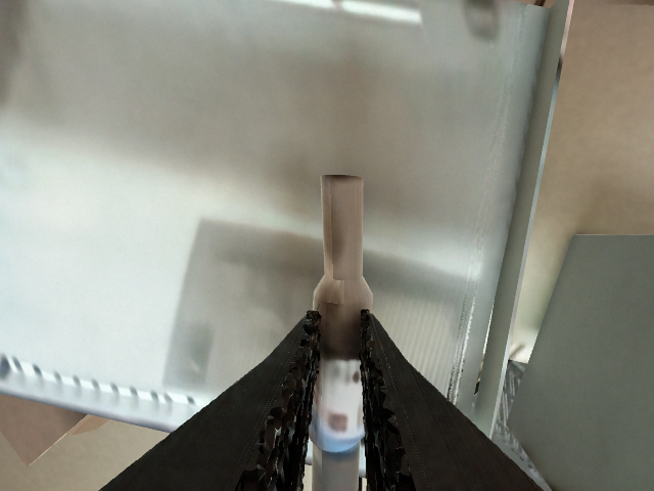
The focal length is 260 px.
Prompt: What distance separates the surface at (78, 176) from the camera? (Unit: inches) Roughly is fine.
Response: approximately 7 in

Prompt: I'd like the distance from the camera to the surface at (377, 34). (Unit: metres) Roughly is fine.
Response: approximately 0.14 m

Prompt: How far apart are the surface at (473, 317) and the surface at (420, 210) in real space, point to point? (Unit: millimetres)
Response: approximately 67 mm

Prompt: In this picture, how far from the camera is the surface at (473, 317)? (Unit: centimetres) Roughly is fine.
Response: approximately 14 cm

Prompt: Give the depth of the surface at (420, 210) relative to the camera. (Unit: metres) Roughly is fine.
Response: approximately 0.14 m

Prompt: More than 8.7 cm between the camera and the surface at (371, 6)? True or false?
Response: true

